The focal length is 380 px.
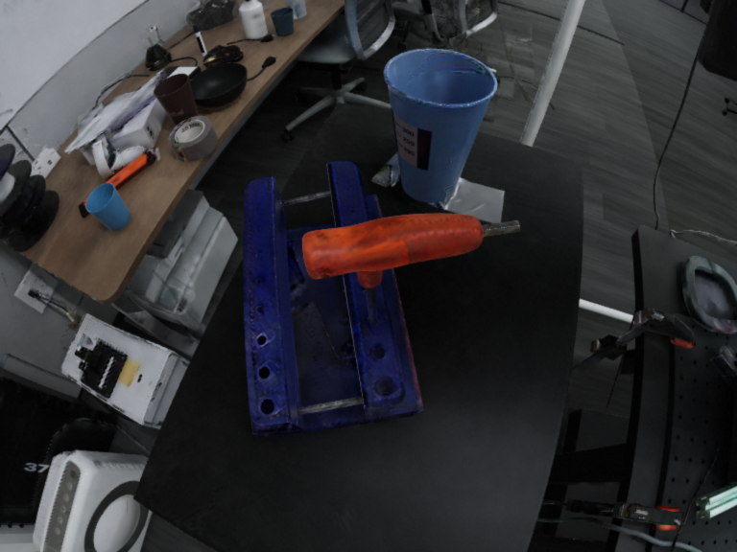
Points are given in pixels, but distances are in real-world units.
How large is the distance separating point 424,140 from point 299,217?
149 mm

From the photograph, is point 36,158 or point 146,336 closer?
point 36,158

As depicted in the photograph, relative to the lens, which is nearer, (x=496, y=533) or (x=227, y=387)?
(x=496, y=533)

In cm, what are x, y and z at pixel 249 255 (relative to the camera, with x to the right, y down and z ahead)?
(-8.3, -1.4, 25.9)

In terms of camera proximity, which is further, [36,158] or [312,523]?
[36,158]

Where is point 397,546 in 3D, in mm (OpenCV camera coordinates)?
(22, 202, 233)

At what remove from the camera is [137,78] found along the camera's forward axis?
1001 millimetres

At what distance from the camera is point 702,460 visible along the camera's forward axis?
29.4 cm

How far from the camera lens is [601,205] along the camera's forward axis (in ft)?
5.150

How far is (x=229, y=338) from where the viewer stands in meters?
0.315

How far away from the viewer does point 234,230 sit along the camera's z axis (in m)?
1.560

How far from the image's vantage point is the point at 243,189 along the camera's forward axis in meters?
1.668

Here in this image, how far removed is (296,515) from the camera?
247 mm

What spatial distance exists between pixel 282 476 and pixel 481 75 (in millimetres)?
365

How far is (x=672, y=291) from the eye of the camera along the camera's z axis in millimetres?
414

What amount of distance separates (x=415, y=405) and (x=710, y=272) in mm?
509

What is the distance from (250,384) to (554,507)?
3.640 feet
